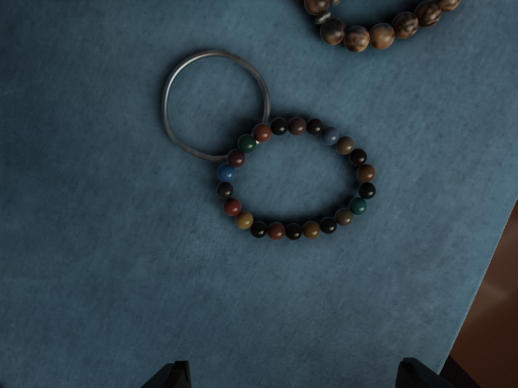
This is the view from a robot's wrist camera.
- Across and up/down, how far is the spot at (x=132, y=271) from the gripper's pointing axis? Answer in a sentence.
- To center the spot at (x=132, y=271) on the tool axis, the gripper moves 0.071 meters left and 0.028 meters down.
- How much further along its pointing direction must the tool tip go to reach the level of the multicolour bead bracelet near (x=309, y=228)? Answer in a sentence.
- The along-axis distance from the fingertips to the multicolour bead bracelet near (x=309, y=228) works out to 0.093 meters.
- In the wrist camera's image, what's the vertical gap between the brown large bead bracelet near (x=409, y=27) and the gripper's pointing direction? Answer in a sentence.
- In the gripper's frame, the brown large bead bracelet near (x=409, y=27) sits relative to its pointing line, up or down, at 0.080 meters up.
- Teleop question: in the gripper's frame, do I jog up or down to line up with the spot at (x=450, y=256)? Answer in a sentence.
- For pointing at the spot at (x=450, y=256), the required vertical shift in the gripper's frame is down.
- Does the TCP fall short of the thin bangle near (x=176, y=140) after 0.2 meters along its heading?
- No
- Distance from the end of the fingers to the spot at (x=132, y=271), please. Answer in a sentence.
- The spot at (x=132, y=271) sits 0.119 meters from the gripper's fingertips.
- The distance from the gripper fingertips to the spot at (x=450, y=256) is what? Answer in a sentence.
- The gap between the jaw tips and the spot at (x=450, y=256) is about 0.131 meters.
